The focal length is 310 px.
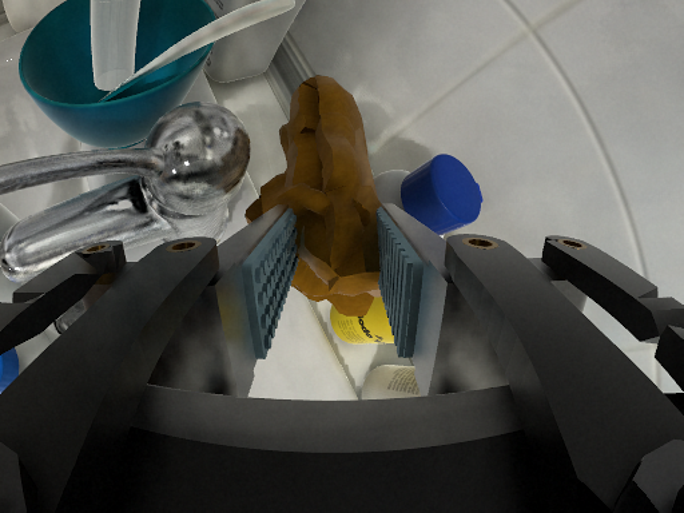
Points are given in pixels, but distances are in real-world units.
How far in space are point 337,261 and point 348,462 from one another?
8.1 cm

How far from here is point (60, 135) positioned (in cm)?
21.1

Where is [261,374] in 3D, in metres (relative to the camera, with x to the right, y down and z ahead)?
(-0.053, 0.078, 0.189)

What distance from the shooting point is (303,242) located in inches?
4.10

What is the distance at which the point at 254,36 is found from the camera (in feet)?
0.651

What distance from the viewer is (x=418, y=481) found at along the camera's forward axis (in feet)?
0.049

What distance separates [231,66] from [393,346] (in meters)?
0.286

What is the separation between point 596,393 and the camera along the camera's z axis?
1.4cm

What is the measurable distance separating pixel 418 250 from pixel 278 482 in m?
0.051

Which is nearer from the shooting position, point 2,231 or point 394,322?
point 394,322

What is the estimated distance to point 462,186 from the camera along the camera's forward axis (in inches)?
5.54

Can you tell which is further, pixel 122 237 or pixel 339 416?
pixel 122 237

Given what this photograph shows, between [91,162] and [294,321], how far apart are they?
164 mm

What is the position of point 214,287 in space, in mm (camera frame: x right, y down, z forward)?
(-18, 5, 42)

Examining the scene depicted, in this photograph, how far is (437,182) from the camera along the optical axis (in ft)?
0.430

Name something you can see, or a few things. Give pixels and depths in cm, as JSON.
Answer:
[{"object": "white mixing spatula", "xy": [235, 22], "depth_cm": 7.0}, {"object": "orange-brown cloth", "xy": [323, 210], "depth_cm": 9.9}, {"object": "chrome tap", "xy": [183, 164], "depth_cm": 10.1}]

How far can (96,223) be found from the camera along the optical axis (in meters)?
0.107
